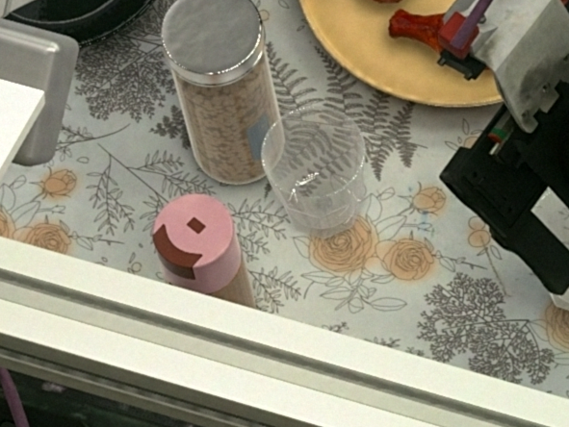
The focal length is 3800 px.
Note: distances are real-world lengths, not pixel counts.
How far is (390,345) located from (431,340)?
0.02 metres

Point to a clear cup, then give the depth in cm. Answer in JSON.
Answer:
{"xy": [324, 145], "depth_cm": 222.6}

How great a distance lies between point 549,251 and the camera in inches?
80.14

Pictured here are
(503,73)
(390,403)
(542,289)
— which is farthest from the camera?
(542,289)

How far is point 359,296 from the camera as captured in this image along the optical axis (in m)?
2.22

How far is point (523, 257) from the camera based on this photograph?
2.03 metres

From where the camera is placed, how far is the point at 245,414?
1.10 metres

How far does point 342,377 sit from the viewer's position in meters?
1.11

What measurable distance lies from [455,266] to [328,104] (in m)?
0.13

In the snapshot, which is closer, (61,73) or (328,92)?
(61,73)

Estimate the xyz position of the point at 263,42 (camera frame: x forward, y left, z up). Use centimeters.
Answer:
(213.8, 1.2, 9.6)

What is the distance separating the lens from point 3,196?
226.7 centimetres

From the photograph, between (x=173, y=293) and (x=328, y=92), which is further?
(x=328, y=92)

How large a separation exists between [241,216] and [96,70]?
5.30 inches

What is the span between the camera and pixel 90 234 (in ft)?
7.38

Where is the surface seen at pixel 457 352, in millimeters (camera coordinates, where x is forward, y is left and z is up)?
(2195, -100, -80)

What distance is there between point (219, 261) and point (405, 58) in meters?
0.23

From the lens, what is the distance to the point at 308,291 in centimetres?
222.1
